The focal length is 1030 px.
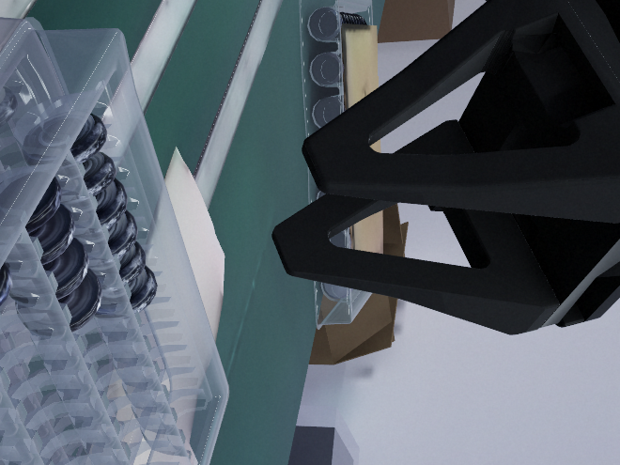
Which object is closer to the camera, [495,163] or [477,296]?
[495,163]

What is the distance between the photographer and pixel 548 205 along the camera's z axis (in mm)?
249

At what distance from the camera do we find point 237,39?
0.982 m

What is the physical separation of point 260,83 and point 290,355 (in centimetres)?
31.4

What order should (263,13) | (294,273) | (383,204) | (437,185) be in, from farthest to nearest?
(263,13)
(383,204)
(294,273)
(437,185)

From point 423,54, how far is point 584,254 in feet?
0.229

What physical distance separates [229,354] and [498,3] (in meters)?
0.712

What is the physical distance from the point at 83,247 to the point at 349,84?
87.3 centimetres

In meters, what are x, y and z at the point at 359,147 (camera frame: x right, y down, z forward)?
(0.012, -0.020, 0.248)

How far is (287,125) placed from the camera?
116.9 cm

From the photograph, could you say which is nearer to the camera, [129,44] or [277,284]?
[129,44]

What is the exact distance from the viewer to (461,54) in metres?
0.260

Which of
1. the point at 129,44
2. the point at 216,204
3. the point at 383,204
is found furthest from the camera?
the point at 216,204

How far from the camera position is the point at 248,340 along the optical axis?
3.298 ft

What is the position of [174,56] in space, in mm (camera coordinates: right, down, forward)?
(-108, -140, 815)

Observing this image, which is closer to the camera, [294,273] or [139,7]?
[294,273]

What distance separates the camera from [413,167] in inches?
9.70

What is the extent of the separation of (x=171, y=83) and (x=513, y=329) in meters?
0.552

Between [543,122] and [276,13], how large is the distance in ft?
2.926

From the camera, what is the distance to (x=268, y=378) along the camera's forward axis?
107.4cm

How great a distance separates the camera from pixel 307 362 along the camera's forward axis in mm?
1248

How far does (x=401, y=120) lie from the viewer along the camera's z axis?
25.8cm

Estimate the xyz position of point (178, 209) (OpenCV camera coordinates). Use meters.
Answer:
(-0.104, -0.018, 0.810)
